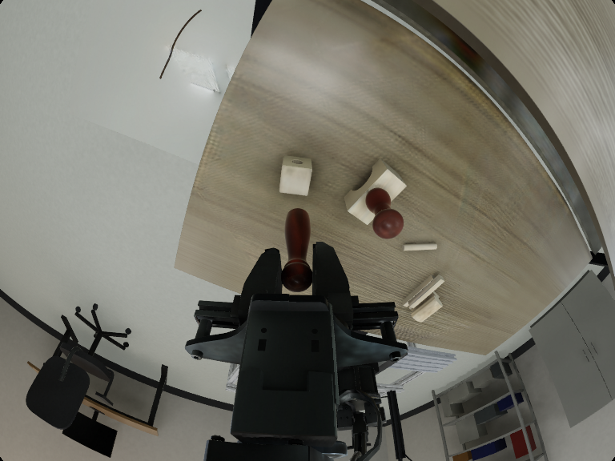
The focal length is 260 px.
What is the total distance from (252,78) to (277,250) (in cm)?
17.2

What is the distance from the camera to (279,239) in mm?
327

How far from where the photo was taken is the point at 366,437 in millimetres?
357

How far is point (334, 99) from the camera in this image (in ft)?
0.751

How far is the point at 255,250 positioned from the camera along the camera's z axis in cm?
33.7

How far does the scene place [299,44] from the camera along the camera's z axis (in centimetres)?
19.7

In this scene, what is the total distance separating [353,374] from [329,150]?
0.427m

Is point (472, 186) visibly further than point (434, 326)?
No

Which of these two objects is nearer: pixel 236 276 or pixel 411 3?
pixel 411 3

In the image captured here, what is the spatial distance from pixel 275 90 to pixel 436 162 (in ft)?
0.616

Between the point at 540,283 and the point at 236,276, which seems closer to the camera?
the point at 236,276

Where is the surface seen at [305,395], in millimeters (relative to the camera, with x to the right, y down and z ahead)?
(-1, 42, 58)

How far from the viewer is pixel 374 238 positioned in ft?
1.069

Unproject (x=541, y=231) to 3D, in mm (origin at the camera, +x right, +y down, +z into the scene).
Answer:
(393, 2, 318)

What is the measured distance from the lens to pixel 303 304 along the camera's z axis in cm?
8.3

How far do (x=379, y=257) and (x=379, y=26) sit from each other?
0.905ft

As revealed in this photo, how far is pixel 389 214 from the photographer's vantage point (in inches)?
8.18
